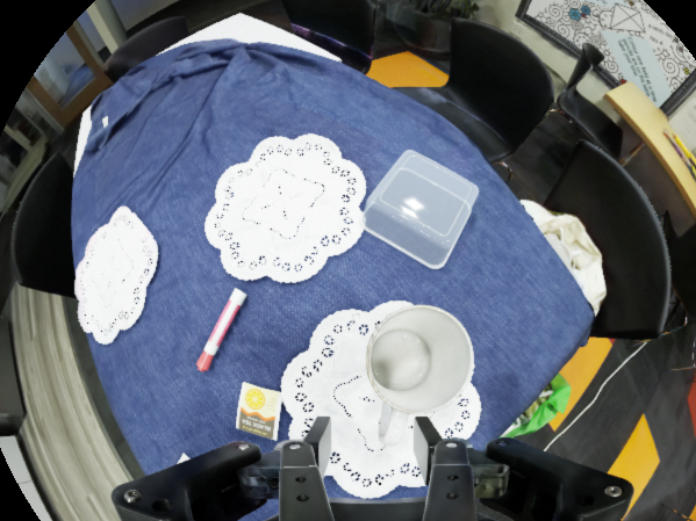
Operator: Would you say the mug at pixel x=410, y=346 is less than 20 inches from the gripper's fingertips?
Robot: Yes.
Operator: Is the surface at x=503, y=294 less than 5 inches away from the gripper tips or not?
Robot: No.
Operator: The surface at x=401, y=274 is on the left or the right of the end effector?
Robot: right
Operator: fingers to the surface at x=167, y=347 how far
Report lengths in inches. Roughly is fine. Number only.
Robot: 14
Operator: How far is the surface at x=401, y=274 from where the picture was taken? Report lengths in inches. Roughly is fine. Number only.
Robot: 14
Operator: Relative to the claw's center line in the wrist camera, how far up or down is the surface at x=401, y=274? Report lengths in inches. Roughly is fine.
Robot: 5 up
